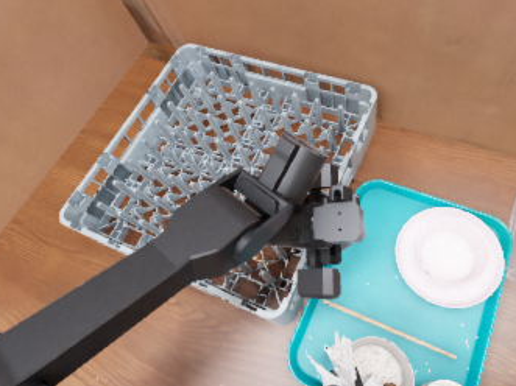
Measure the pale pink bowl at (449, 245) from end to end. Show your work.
Physical size ≈ 11.8 cm
Edge pixels: (454, 218), (454, 284)
Size in the image = 284 - 218 = 66 px
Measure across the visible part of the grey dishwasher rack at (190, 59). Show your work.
Physical size ≈ 59.5 cm
Edge pixels: (90, 170), (364, 84)
Size in the image = √((364 - 90)² + (170 - 84)²) = 287 px
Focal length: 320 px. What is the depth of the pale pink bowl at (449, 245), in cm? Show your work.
Distance = focal length × physical size / size in the image = 320 × 11.8 / 66 = 57.2 cm
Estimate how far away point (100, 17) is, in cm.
79.3
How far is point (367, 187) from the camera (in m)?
0.67
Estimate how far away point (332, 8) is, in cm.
54.6
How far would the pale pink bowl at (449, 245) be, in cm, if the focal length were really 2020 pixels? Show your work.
Distance = focal length × physical size / size in the image = 2020 × 11.8 / 66 = 361.2 cm
